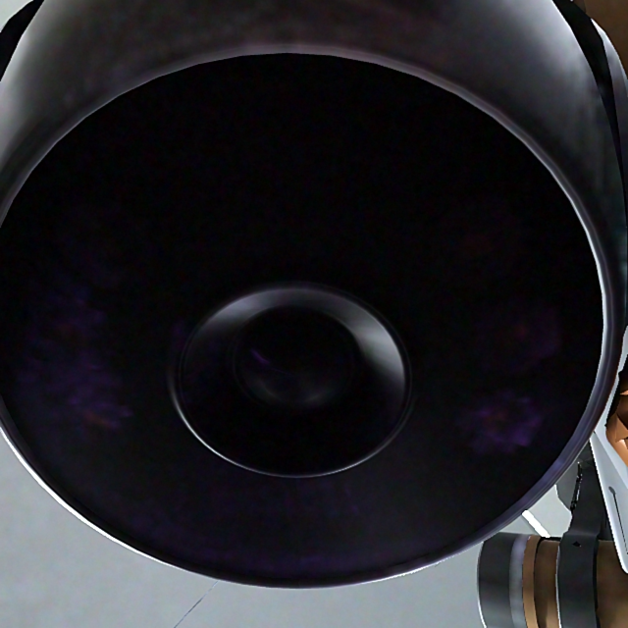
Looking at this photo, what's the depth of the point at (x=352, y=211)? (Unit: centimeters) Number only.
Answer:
5.2
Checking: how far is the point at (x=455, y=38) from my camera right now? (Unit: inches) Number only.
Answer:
1.8
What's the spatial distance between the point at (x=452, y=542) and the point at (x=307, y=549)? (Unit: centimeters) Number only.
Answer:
1.9
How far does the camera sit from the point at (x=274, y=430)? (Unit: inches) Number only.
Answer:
2.6
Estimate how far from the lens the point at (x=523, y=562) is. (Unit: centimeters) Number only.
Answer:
27.6
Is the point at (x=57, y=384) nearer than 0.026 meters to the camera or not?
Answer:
No
